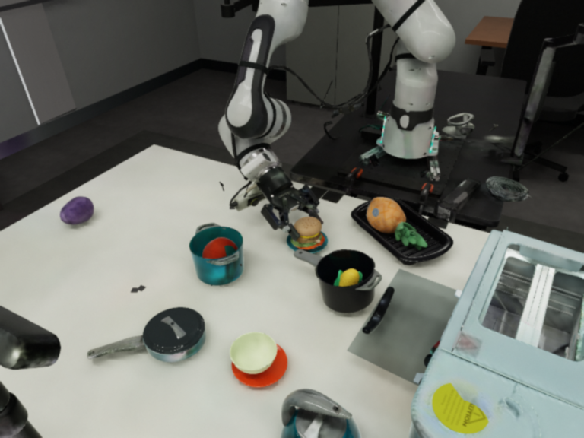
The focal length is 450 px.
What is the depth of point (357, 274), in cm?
88.5
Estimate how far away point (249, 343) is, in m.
0.818
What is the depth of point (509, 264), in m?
0.795
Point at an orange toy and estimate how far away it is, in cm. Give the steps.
Pixel: (391, 217)
Edges: (368, 205), (421, 236)
Apparent size = sqrt((421 - 368)^2 + (236 - 205)^2) = 61 px
Physical size: about 15.0 cm
Depth = focal length * physical size / apparent size = 450 * 15.0 / 61 = 110.7 cm
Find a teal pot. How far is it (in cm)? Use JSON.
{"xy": [215, 267], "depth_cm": 93.8}
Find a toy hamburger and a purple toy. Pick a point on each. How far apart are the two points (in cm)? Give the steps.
Toy hamburger: at (305, 226), depth: about 103.2 cm
Purple toy: at (74, 216), depth: about 113.3 cm
Gap in the image plane: about 57.5 cm
Depth gap = 113.3 - 103.2 = 10.1 cm
Total distance = sqrt(gap in the image plane^2 + depth gap^2) = sqrt(57.5^2 + 10.1^2) = 58.4 cm
